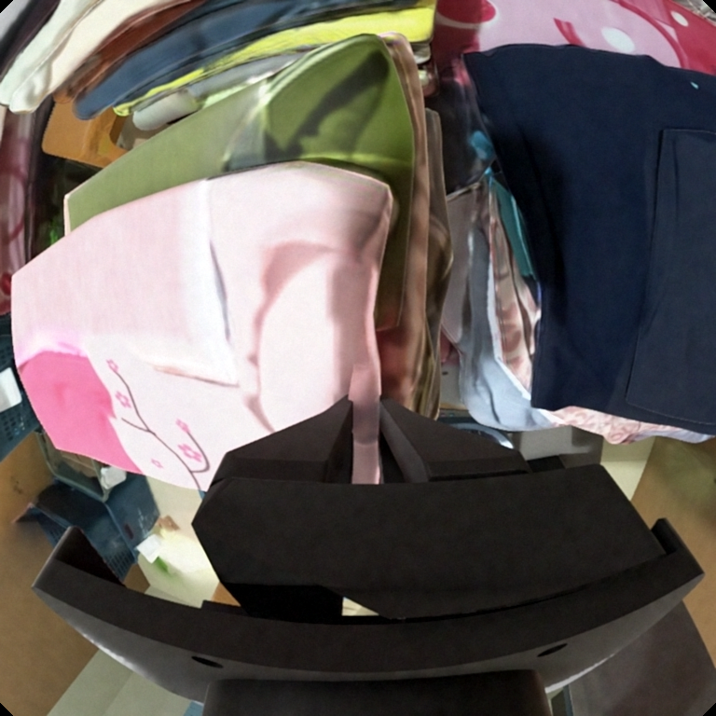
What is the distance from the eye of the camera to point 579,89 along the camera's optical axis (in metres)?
0.229

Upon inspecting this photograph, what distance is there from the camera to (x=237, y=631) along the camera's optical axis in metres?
0.027

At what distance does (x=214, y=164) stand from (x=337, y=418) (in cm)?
11.9

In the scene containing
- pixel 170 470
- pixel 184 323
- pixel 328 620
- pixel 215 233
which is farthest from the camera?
pixel 170 470

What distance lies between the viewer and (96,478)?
46.19 inches

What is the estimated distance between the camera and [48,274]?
0.152m

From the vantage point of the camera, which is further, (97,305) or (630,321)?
(630,321)

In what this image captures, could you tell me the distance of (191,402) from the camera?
152 mm

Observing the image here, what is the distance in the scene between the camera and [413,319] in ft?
0.473

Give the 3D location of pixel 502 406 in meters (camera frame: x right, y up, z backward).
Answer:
(0.165, -0.056, -0.366)

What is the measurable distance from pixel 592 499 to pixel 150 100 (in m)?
0.376

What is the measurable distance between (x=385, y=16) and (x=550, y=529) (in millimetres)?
280

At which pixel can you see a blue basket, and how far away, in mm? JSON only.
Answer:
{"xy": [133, 506], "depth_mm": 1255}

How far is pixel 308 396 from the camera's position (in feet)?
0.440

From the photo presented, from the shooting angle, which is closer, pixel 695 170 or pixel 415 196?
pixel 415 196

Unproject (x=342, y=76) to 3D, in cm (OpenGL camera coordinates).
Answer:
(-0.6, 10.7, -9.9)

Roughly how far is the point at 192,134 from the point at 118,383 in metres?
0.138

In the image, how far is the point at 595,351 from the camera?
0.293 metres
